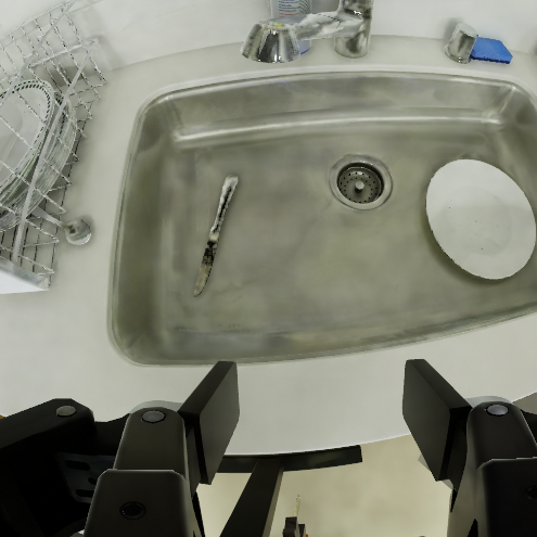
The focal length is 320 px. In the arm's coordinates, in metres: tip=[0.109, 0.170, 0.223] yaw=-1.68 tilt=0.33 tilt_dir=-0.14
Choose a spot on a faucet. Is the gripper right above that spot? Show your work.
Faucet: at (273, 36)
Going straight down, the gripper lands at: (312, 363)
Offset right in the picture ≈ -0.036 m
Offset up in the picture ≈ 0.265 m
Picture right, in the arm's axes = (cos(yaw), sin(yaw)) = (cos(-1.68), sin(-1.68)) = (-0.109, -0.994)
Picture up, in the arm's axes = (-sin(yaw), cos(yaw)) = (0.994, -0.109)
Move = offset right × picture right + offset up × picture up = -0.036 × (-0.109, -0.994) + 0.265 × (0.994, -0.109) = (0.267, 0.007) m
New position = tip + move = (0.109, 0.170) + (0.267, 0.007) = (0.376, 0.177) m
Length of the move = √(0.267² + 0.007²) = 0.267 m
Lined up (within 0.02 m)? 0.267 ≥ 0.02, so no
